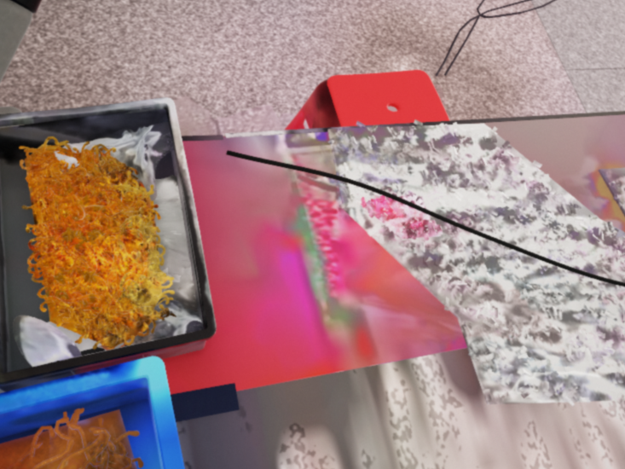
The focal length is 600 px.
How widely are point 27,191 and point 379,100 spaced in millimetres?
865

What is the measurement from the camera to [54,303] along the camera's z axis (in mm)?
853

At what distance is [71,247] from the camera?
2.856ft

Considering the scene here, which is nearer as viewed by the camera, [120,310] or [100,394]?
[100,394]

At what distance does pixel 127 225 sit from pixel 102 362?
220mm

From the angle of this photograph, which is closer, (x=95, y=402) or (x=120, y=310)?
(x=95, y=402)

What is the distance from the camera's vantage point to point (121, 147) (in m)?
1.00

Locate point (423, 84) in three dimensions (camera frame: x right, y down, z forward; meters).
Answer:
(0.289, -0.390, 1.565)

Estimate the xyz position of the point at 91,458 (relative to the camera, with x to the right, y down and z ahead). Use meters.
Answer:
(-0.273, 0.276, 0.743)

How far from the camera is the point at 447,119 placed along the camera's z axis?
1527mm

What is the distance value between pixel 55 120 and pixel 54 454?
1.631ft

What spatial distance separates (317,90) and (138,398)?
93.7 centimetres

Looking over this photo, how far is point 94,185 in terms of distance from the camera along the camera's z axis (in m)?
0.93

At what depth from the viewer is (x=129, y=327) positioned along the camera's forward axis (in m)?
0.87

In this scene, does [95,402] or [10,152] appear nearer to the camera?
[95,402]

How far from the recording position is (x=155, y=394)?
74.5cm

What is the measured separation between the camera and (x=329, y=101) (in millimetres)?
1484

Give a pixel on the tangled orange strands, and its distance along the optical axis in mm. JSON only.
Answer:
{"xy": [97, 443], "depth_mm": 774}
